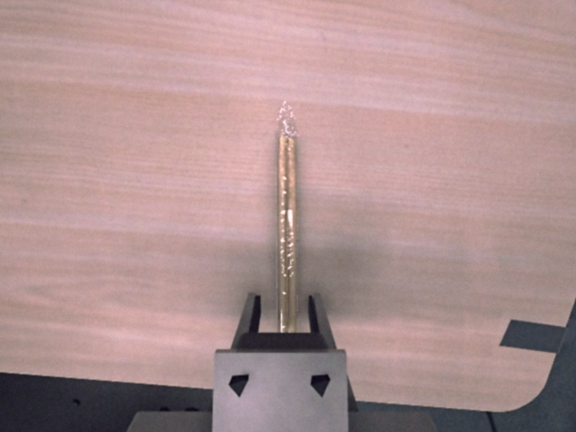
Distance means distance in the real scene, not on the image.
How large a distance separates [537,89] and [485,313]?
0.431ft

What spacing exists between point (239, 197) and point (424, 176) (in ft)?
0.348

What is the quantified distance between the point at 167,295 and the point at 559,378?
1246mm

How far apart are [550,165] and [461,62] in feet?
0.254

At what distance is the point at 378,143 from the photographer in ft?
0.481

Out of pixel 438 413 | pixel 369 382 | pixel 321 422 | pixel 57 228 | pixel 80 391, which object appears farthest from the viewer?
pixel 438 413

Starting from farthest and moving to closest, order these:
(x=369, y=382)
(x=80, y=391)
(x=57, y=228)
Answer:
1. (x=80, y=391)
2. (x=369, y=382)
3. (x=57, y=228)

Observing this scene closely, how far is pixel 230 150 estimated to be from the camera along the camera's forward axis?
0.148 meters

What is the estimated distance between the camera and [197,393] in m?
0.408

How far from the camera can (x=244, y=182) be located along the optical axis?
0.152 m

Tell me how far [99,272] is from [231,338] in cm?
9.2

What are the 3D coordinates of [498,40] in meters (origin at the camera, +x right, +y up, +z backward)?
(0.107, 0.089, -0.136)

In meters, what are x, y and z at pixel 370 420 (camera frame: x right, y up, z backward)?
(0.024, -0.059, -0.076)

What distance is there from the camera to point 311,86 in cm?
14.1

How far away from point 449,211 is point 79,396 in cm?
56.6

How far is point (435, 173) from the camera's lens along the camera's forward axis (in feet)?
0.493

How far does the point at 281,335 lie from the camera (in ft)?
0.225

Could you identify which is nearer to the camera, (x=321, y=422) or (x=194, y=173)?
(x=321, y=422)

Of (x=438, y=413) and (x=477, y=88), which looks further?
(x=438, y=413)

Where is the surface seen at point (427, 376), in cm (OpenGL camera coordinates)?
(9.3, -10.8, -17.8)

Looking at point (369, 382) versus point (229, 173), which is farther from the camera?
point (369, 382)

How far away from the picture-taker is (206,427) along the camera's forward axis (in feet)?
0.243

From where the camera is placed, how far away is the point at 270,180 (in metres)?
0.151
